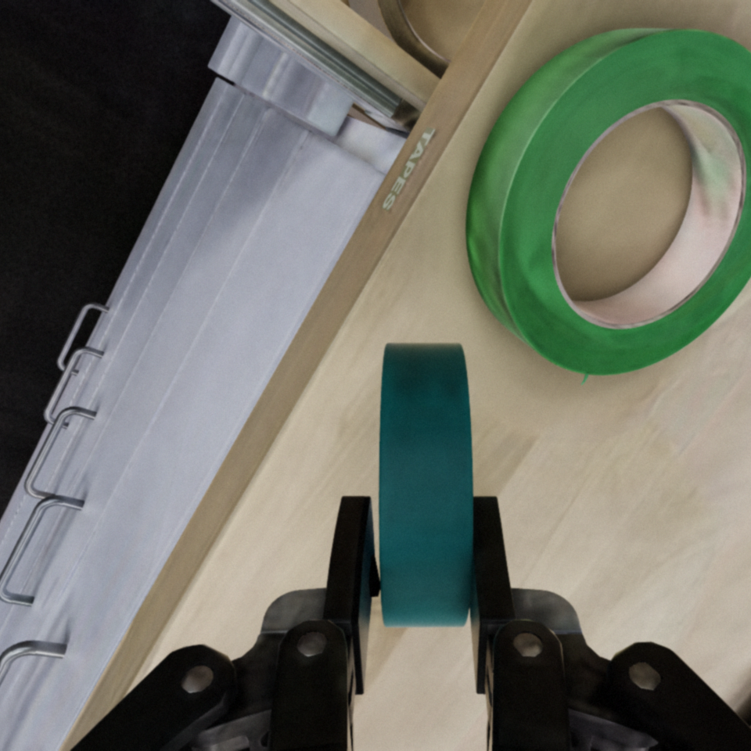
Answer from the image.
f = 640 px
**Please tell me whether the teal tape roll seen at (429, 374) or the green tape seen at (726, 156) is farther from the camera.**
green tape

**Tell me how wide the teal tape roll seen at (429, 374) is. Use centimetres. Digits only.**
2.0

**Need the teal tape roll seen at (429, 374)'s length. Use centimetres. Digits only.**
6.6

